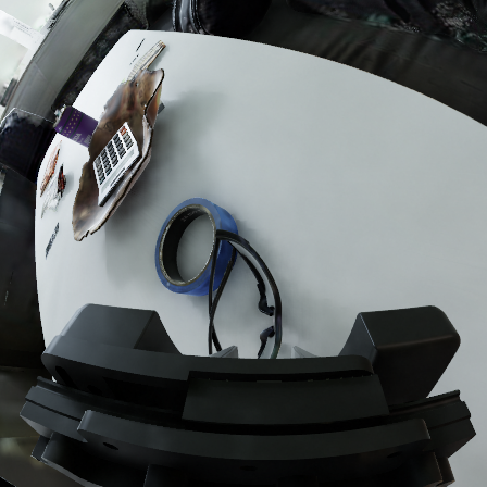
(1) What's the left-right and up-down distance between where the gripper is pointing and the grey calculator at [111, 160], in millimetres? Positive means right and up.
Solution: [-252, +55]
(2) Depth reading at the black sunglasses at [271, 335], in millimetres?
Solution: 203
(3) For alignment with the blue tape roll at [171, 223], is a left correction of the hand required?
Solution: Yes.
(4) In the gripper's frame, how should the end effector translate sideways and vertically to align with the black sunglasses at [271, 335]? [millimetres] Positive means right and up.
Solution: [+4, -30]
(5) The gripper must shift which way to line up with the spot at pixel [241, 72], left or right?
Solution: left
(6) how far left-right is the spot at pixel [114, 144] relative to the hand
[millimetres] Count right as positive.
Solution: -256
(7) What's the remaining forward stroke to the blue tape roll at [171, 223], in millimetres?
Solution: 151
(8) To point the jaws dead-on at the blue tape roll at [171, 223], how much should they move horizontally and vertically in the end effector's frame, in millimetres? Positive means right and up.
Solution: [-100, +11]
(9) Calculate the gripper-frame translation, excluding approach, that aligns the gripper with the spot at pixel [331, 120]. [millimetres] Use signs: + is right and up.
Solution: [+60, +115]
